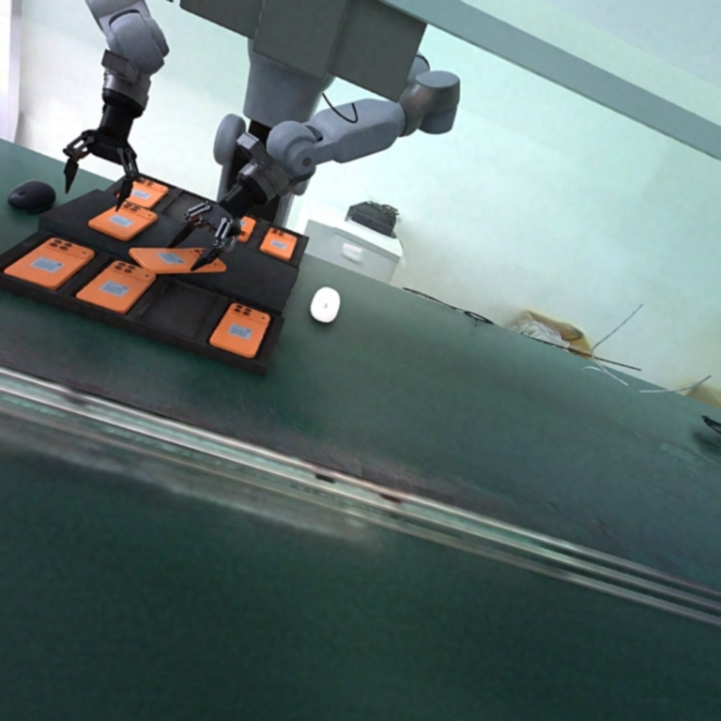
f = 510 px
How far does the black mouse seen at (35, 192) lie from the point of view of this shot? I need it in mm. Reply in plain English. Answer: The estimated depth of the black mouse seen at (35, 192) from the camera is 1020 millimeters.
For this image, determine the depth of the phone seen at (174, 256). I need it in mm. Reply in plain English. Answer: Along the camera's viewing axis, the phone seen at (174, 256) is 927 millimeters out.
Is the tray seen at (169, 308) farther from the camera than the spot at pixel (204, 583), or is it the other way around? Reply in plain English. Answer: Between the tray seen at (169, 308) and the spot at pixel (204, 583), the object deeper in the scene is the tray seen at (169, 308).
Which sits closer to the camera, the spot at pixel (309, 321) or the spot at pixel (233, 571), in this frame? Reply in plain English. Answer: From the camera's viewpoint, the closer of the spot at pixel (309, 321) and the spot at pixel (233, 571) is the spot at pixel (233, 571).
